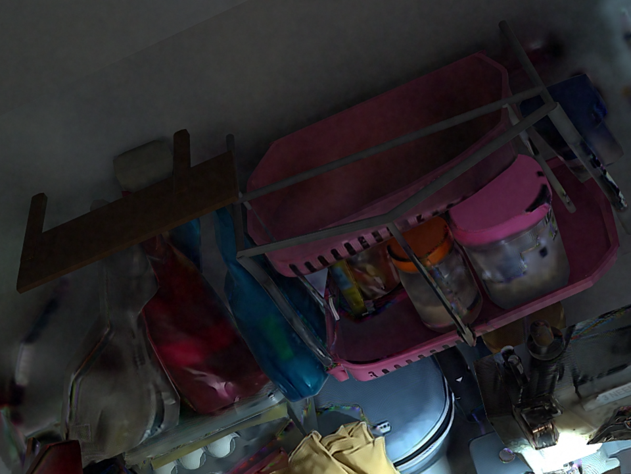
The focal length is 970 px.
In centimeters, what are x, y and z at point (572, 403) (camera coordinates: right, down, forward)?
(26.7, 17.3, 100.6)

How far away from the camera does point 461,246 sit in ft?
4.423

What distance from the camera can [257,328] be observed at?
3.999 ft

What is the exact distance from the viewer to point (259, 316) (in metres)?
1.209

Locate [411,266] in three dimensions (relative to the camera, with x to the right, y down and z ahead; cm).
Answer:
(11.5, 3.5, 116.4)

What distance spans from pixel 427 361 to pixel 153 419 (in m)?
0.403

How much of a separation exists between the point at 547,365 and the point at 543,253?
176 mm

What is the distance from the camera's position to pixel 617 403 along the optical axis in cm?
101.0

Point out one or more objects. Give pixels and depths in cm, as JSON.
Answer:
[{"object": "clear bag", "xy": [129, 383], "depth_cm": 133.6}, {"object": "yellow packet", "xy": [342, 283], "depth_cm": 128.8}]

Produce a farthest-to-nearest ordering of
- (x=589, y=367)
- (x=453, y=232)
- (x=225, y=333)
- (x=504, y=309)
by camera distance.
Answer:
(x=225, y=333), (x=504, y=309), (x=453, y=232), (x=589, y=367)

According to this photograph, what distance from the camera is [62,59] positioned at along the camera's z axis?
121.3cm

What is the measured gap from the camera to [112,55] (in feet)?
3.996

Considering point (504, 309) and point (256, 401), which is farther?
point (256, 401)

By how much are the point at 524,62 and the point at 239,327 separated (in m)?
0.484

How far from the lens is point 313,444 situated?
52.51 inches

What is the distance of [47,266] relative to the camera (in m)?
1.196

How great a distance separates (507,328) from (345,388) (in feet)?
0.845

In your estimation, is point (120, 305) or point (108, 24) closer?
point (108, 24)
